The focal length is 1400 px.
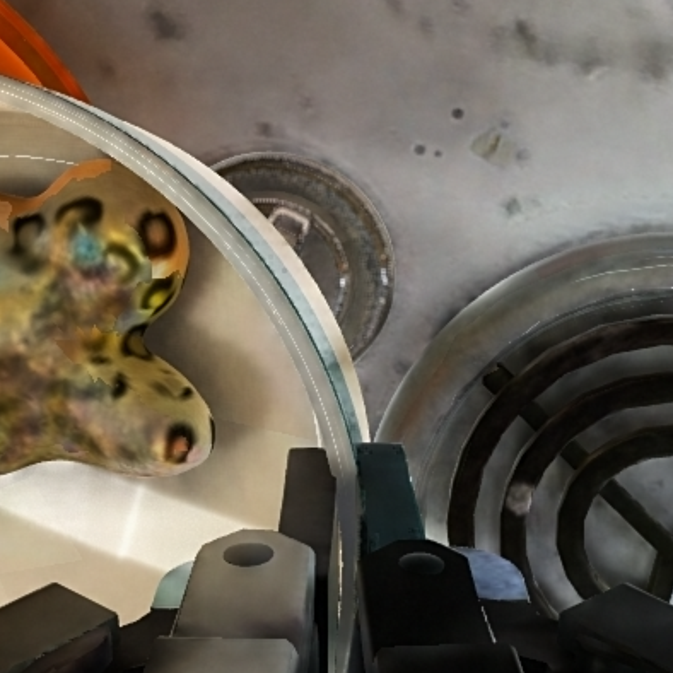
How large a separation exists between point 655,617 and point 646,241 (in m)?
0.175

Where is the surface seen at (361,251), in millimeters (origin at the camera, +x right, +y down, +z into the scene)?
(5, -18, 300)

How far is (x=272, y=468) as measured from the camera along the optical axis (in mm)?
226

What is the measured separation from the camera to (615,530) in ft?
0.997

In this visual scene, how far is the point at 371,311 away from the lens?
302 millimetres

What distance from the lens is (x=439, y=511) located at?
0.306 metres

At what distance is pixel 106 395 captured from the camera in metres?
0.204

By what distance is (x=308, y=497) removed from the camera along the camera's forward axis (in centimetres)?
16.1

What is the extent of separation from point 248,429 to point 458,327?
0.085m

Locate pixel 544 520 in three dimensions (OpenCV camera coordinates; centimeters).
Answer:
(4.6, 4.0, 30.4)

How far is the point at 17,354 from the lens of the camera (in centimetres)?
20.3

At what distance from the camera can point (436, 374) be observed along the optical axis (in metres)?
0.297

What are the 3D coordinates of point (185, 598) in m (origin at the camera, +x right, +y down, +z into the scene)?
(-0.014, 0.024, 0.126)

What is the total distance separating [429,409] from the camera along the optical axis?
0.297 metres

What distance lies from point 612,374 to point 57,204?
0.139m
